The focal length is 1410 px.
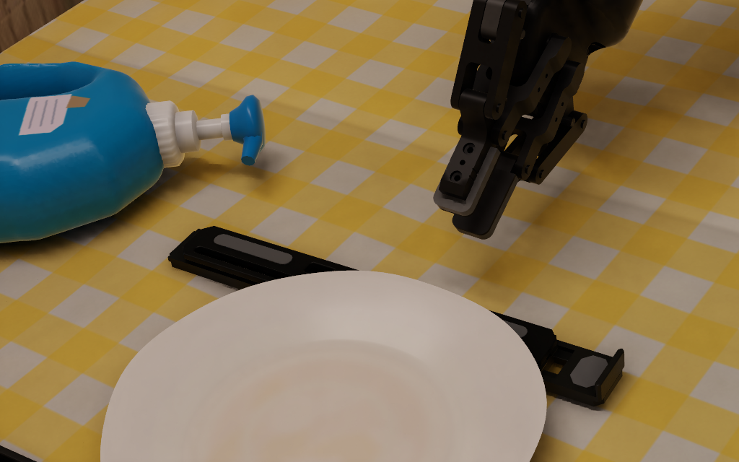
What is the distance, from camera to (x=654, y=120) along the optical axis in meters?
0.856

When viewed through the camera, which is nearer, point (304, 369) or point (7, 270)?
point (304, 369)

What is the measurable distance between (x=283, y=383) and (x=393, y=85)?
294 millimetres

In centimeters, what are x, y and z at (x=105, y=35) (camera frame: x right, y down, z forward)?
(-19.3, -14.3, 103.1)

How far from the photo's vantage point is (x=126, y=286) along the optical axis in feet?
2.596

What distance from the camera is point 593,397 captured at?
26.26 inches

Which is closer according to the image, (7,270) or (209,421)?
(209,421)

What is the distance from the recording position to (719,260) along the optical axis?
0.747m

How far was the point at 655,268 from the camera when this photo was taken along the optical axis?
29.40 inches

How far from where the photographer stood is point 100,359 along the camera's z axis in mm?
745

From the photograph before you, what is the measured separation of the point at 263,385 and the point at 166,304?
105 millimetres

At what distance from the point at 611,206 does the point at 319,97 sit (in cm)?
22.6

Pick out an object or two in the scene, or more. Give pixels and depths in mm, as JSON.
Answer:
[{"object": "blue detergent bottle", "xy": [190, 131], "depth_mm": 838}]

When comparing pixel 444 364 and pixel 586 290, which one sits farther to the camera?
pixel 586 290

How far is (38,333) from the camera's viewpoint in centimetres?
76.9

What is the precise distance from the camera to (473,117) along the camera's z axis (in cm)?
70.2

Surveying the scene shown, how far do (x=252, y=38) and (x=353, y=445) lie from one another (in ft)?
1.393

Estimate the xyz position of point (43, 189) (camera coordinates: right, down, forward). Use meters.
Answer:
(-0.184, -0.023, 0.798)
